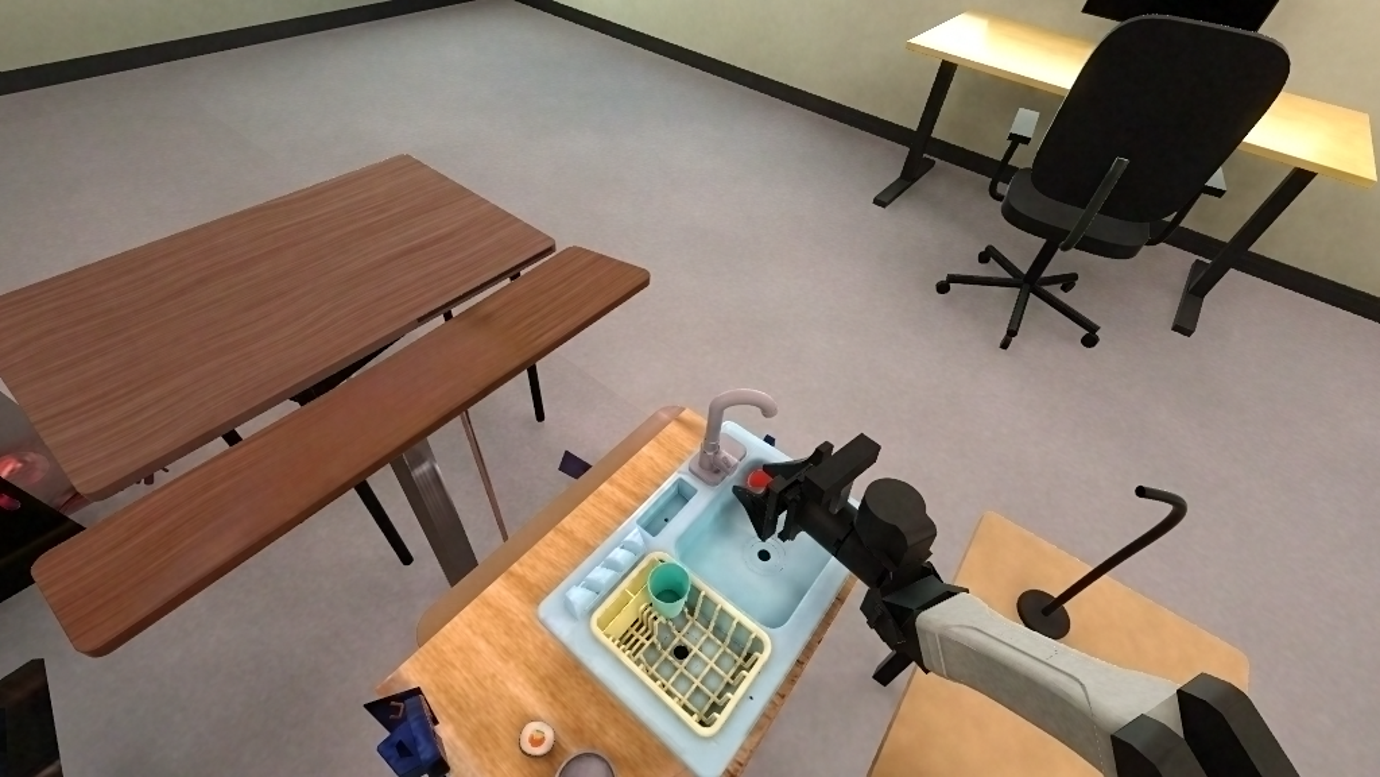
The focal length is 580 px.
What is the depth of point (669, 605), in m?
0.661
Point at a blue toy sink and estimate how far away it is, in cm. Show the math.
Position in the image: (674, 520)
Opposite edges: (639, 507), (804, 646)
Span in pixels = sqrt((804 - 639)^2 + (646 - 507)^2) = 216 px
Physical span: about 26.6 cm
Depth = focal length * physical span / span in pixels = 580 * 26.6 / 216 = 71.4 cm
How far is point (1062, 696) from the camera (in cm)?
39.6
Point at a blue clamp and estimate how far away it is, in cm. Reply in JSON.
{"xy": [422, 749], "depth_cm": 58.5}
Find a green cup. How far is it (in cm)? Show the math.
Position in the image: (662, 576)
Opposite edges: (657, 612), (676, 563)
Span in pixels = sqrt((676 - 657)^2 + (612 - 563)^2) = 53 px
Physical span: about 6.1 cm
Depth = focal length * physical span / span in pixels = 580 * 6.1 / 53 = 66.8 cm
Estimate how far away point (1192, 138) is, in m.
1.637
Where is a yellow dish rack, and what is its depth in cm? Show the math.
Position in the image: (621, 618)
Opposite edges: (622, 582), (742, 694)
Span in pixels = sqrt((742 - 622)^2 + (694 - 582)^2) = 164 px
Physical span: about 18.4 cm
Depth = focal length * physical span / span in pixels = 580 * 18.4 / 164 = 65.1 cm
